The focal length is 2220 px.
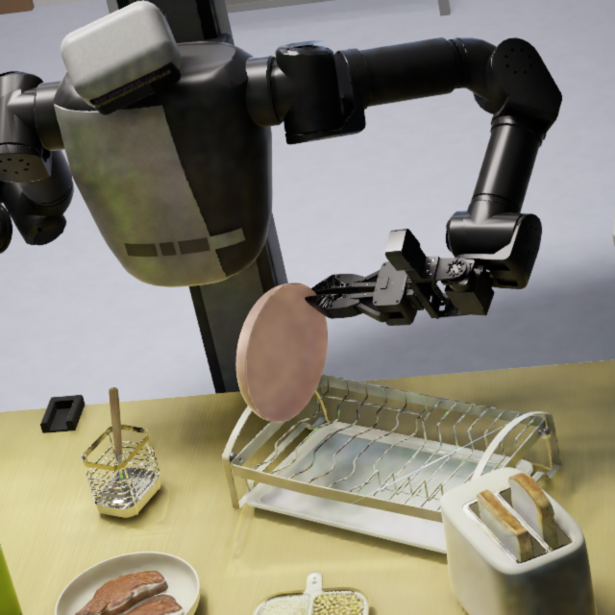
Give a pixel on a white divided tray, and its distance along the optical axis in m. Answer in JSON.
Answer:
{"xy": [317, 582], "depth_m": 3.100}

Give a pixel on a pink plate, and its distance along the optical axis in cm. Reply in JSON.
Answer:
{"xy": [294, 375], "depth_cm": 335.0}

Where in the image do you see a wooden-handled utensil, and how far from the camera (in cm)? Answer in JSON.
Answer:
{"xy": [112, 397], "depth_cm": 338.4}

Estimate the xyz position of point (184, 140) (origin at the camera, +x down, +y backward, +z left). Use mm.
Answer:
(-243, -3225, 180)

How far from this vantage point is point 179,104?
3.21m

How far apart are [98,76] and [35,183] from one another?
40.9cm

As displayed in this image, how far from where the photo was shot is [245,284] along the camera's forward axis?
363.3 cm

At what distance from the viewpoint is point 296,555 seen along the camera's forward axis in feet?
10.50

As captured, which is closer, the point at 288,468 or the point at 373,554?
the point at 373,554

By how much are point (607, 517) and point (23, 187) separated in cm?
106.7

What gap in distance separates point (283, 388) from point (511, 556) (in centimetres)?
60.9

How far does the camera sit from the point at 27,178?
3.37 metres

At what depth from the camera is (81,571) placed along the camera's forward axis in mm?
3265

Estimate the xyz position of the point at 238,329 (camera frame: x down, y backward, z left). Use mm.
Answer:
(36, -3681, 114)

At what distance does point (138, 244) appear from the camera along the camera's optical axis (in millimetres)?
3337

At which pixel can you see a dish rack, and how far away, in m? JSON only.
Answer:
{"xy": [234, 457], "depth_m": 3.294}

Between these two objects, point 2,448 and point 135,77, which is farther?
point 2,448

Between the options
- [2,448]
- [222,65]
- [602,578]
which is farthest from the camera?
[2,448]

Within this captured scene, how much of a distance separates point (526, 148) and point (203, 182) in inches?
18.83

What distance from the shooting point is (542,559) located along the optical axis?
2.82m

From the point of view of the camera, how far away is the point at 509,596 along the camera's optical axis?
2.83 meters
